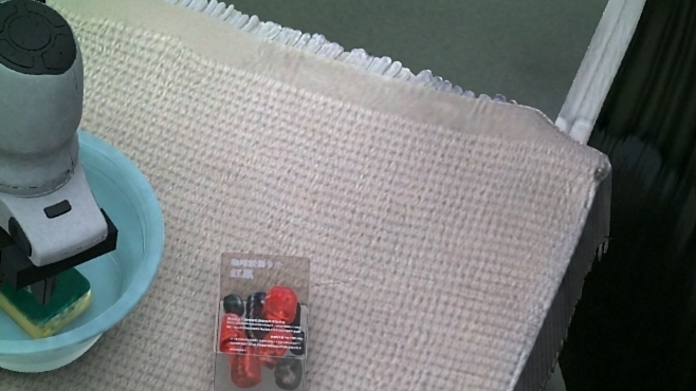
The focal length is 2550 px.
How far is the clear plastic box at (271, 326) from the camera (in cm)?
227.3
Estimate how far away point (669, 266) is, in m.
2.696
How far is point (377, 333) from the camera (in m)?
2.374
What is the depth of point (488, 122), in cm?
252.2
